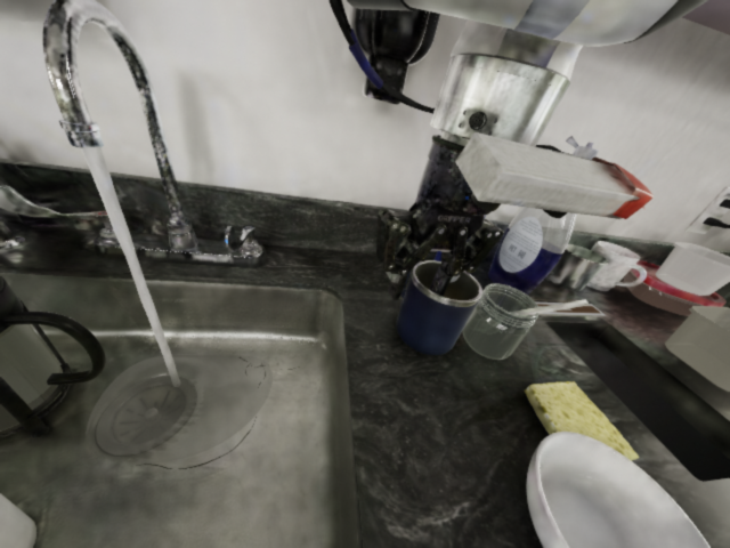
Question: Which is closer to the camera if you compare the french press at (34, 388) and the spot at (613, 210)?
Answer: The spot at (613, 210).

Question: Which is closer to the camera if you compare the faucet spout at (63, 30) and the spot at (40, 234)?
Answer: The faucet spout at (63, 30).

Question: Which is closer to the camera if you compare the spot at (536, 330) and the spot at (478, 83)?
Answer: The spot at (478, 83).

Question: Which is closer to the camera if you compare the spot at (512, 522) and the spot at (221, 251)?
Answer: The spot at (512, 522).

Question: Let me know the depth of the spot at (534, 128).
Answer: ~18.3cm.

